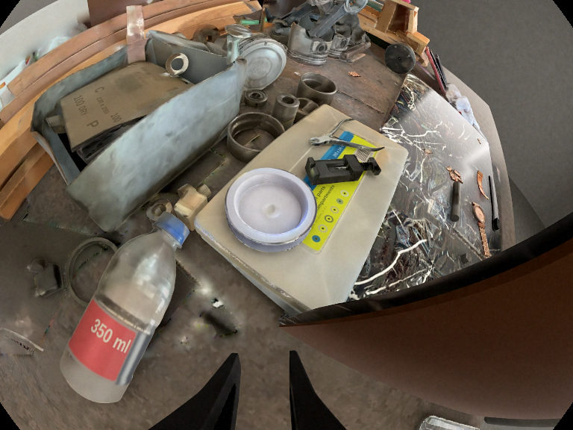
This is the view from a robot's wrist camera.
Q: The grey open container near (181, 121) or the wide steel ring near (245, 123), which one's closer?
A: The grey open container.
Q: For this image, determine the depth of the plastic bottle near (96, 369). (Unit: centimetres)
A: 10.4 centimetres.
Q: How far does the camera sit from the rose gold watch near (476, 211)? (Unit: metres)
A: 0.354 metres.
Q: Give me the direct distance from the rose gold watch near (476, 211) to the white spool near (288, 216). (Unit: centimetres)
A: 39.8 centimetres.
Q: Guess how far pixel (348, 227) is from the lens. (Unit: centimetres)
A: 21.2 centimetres.
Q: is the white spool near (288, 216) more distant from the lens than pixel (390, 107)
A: No.
